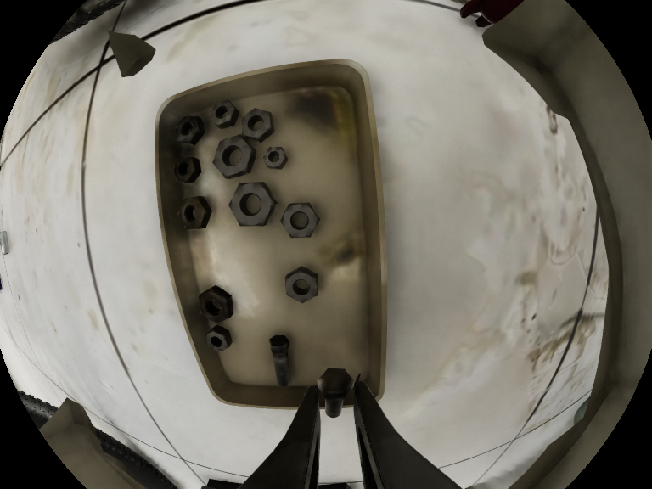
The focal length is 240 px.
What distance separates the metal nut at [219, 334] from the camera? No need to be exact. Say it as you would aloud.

Eleven centimetres.

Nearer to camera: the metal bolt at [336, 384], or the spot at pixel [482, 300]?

The metal bolt at [336, 384].

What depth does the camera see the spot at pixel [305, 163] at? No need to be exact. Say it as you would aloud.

Ten centimetres.

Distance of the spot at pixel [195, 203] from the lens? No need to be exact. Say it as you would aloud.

Ten centimetres.

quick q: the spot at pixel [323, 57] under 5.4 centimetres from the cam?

No.

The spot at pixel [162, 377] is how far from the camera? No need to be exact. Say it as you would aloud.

Thirteen centimetres.

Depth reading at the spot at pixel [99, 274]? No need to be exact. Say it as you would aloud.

Eleven centimetres.

